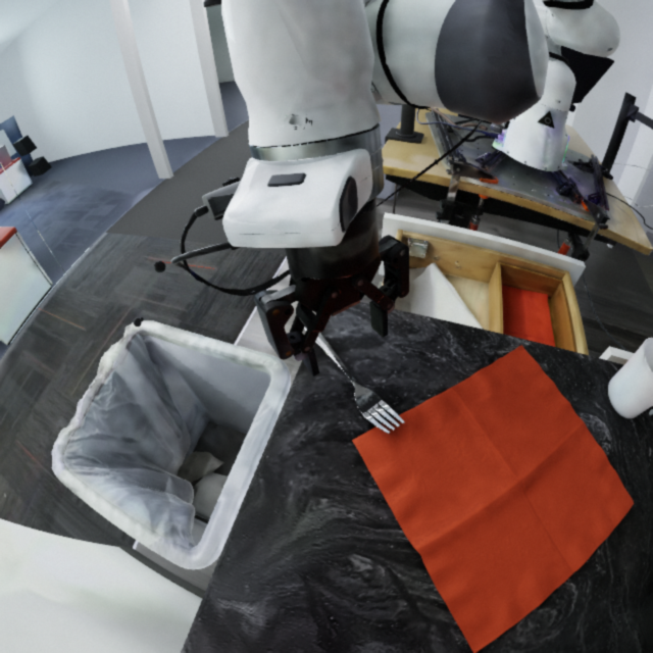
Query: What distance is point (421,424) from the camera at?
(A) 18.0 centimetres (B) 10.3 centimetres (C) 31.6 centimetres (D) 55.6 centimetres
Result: C
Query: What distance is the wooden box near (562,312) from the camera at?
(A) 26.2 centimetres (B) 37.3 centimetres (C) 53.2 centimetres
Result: C
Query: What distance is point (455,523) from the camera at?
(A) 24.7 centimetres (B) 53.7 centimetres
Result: A
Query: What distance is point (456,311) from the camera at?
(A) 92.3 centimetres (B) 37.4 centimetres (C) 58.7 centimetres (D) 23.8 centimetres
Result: C
